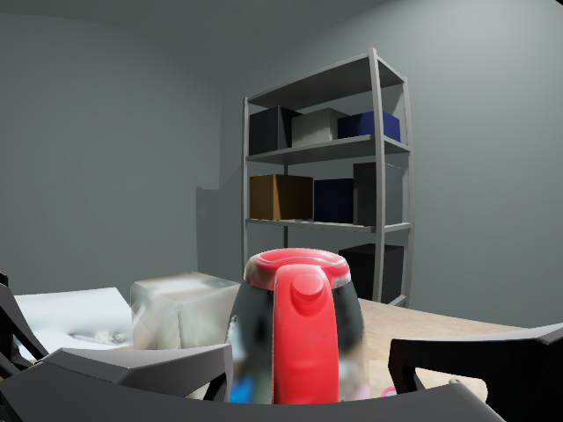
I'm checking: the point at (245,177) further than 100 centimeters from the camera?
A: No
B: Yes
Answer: B
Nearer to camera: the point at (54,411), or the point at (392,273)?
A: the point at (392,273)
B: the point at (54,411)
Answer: B
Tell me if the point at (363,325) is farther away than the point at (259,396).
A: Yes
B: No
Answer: A
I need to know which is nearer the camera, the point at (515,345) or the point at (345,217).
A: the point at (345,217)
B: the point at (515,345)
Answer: B
